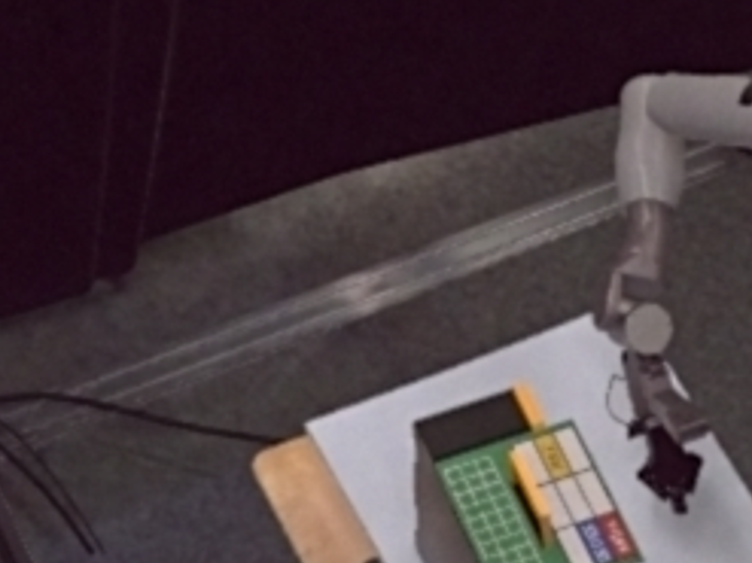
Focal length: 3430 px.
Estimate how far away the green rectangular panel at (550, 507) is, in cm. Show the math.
Physical size ~ 19.2 cm
Edges: (472, 545), (605, 481)
Size in the image = sqrt((605 - 472)**2 + (545 - 481)**2) = 148 px
Distance = focal length * physical size / size in the image = 3430 * 19.2 / 148 = 445.0 cm
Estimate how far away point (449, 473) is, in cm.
433.5
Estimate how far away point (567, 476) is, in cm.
433.2
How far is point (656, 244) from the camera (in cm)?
454.2
